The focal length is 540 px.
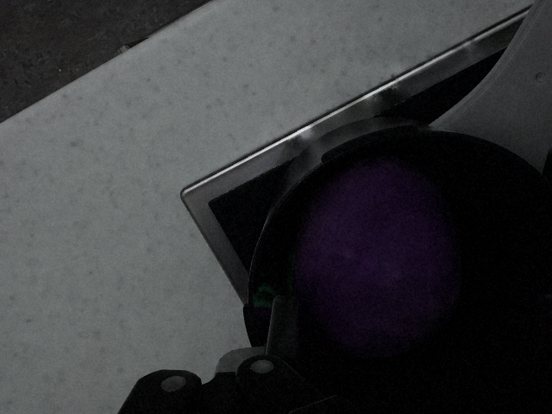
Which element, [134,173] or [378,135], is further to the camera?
[134,173]

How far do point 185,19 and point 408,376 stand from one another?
0.608 feet

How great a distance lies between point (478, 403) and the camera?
203 mm

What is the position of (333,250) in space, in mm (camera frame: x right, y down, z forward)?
(22, 17, 207)

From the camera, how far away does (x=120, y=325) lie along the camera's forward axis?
0.29 meters

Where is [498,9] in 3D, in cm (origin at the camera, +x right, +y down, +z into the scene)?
(9.9, -8.7, 23.8)

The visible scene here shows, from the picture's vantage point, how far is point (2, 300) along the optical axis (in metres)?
0.29

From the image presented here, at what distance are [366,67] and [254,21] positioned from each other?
2.17 inches

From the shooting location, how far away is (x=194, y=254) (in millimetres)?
275

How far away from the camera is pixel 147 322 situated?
28.6 cm

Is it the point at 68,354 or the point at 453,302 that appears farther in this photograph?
the point at 68,354

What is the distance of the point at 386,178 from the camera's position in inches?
8.21

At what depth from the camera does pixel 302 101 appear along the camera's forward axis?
0.25 meters

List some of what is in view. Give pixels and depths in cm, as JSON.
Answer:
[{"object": "purple plush toy", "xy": [373, 300], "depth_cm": 20.6}]

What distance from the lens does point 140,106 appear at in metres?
0.26

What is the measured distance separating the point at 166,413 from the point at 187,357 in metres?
0.19

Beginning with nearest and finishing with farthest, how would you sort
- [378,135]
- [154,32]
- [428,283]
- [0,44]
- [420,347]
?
[378,135] < [428,283] < [420,347] < [154,32] < [0,44]
